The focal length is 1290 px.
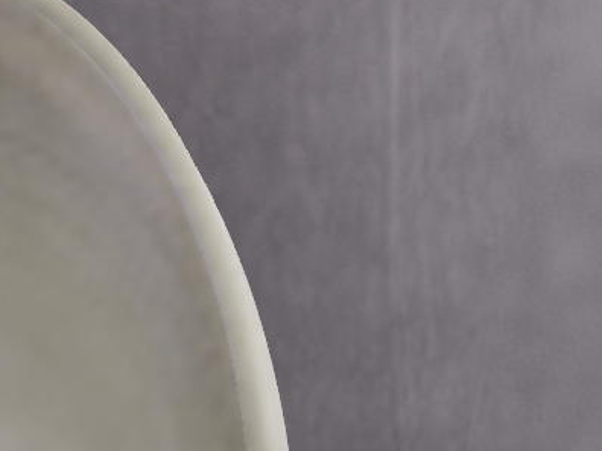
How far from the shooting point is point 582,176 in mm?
427

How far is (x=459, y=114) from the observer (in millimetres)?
407

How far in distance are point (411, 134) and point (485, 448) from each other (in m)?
0.097

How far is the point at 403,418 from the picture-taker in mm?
361

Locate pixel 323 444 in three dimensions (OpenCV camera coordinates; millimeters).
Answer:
(6, 59, 345)

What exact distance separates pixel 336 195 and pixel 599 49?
0.429ft

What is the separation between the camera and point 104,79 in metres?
0.164

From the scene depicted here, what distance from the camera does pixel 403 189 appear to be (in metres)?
0.386

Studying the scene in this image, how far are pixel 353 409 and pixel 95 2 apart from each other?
0.132m

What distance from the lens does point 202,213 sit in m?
0.141

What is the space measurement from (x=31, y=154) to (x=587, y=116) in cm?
28.3

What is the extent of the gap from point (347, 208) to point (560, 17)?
12.2cm

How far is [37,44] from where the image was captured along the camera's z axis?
0.178 m

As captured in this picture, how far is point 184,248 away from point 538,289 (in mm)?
254

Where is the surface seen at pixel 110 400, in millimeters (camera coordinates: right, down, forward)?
(-26, 24, 172)

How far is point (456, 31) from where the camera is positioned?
0.417 meters

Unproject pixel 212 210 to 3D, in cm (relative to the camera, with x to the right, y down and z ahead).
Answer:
(-1.0, -0.2, 14.1)

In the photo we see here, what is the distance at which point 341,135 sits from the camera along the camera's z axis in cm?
38.0
